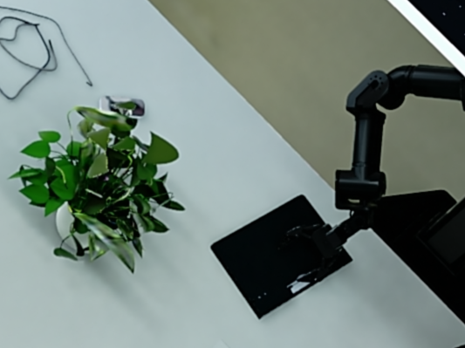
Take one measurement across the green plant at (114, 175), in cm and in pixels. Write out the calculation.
Actual size ≈ 35.8 cm
Endpoints: (57, 228), (158, 135)
Size in the image = √((158 - 57)² + (228 - 135)²) = 137 px
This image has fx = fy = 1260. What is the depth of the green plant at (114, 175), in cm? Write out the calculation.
Depth = focal length · actual size / size in the image = 1260 · 35.8 / 137 = 329.3 cm
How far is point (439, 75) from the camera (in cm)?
322.7
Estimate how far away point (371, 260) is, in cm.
350.9
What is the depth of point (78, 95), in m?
3.44
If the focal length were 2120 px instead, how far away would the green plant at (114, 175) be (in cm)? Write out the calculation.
Depth = focal length · actual size / size in the image = 2120 · 35.8 / 137 = 554.0 cm
